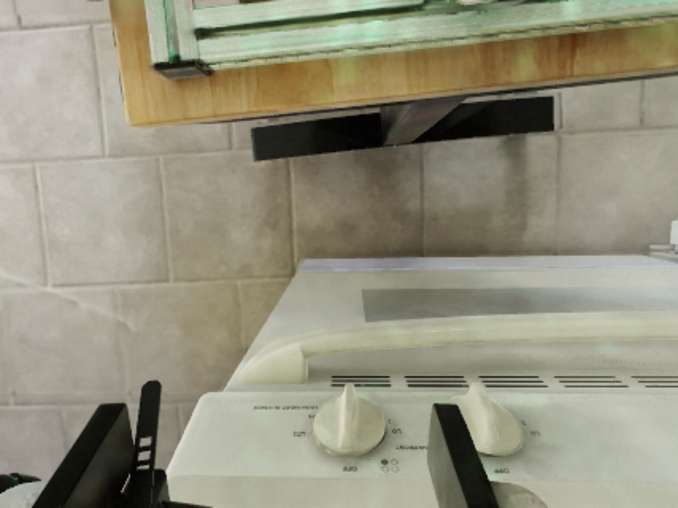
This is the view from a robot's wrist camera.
Which is the far one, the burner knob at pixel (x=339, y=427) or the oven door at pixel (x=543, y=326)?
(a) the burner knob
(b) the oven door
-> b
Which one is deeper in the image, the spot at pixel (x=35, y=375) or the spot at pixel (x=537, y=108)?
(a) the spot at pixel (x=537, y=108)
(b) the spot at pixel (x=35, y=375)
-> b
Where along the depth axis is the spot at pixel (x=29, y=51), counting from the camera?
(a) 112.8 cm
(b) 63.0 cm
-> a
How far is the spot at pixel (x=80, y=359) away from the spot at pixel (x=537, y=108)?
(a) 120.9 cm
(b) 41.8 cm
(c) 84.8 cm
(d) 59.6 cm
-> a
Roughly how much farther back than the spot at pixel (x=613, y=350) is the spot at pixel (x=140, y=351)?
(a) 160.6 cm
(b) 74.3 cm
(c) 751.1 cm
(d) 347.3 cm
-> b
Estimate the distance from the camera to the spot at pixel (x=80, y=359).
(a) 628.7 cm
(b) 122.5 cm
(c) 211.3 cm
(d) 364.4 cm
-> b
Range to the spot at pixel (x=473, y=232)?
(a) 79.3 cm
(b) 116.1 cm
(c) 54.2 cm
-> b
